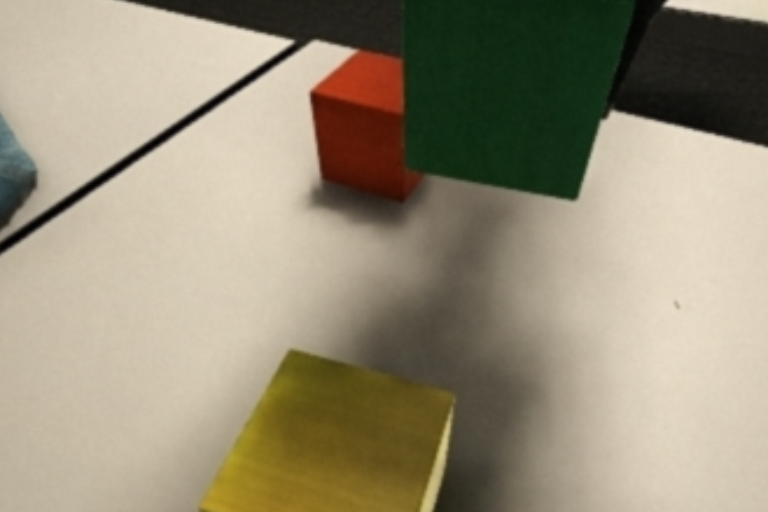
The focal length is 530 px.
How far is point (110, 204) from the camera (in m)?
0.279
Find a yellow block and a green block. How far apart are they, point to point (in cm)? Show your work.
Yellow block: pixel (369, 459), depth: about 13.3 cm
Green block: pixel (489, 68), depth: about 12.7 cm
Offset across the image: about 9.8 cm
Depth offset = 13.3 - 12.7 = 0.6 cm
Total distance = sqrt(offset across the image^2 + depth offset^2) = sqrt(9.8^2 + 0.6^2) = 9.8 cm
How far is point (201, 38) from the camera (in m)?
0.409
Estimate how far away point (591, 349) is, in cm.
21.8
